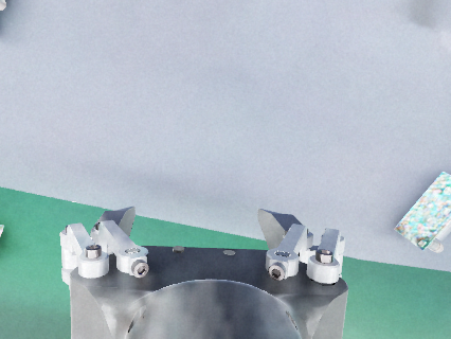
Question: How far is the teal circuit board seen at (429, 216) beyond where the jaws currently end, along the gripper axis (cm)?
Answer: 4.8 cm

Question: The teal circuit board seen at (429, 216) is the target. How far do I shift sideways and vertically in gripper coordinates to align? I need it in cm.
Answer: 18.9 cm right and 2.0 cm down

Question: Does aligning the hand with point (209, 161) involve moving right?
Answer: yes

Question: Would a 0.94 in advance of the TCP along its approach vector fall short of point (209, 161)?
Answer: yes

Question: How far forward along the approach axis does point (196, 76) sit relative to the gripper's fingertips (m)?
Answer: 0.048 m

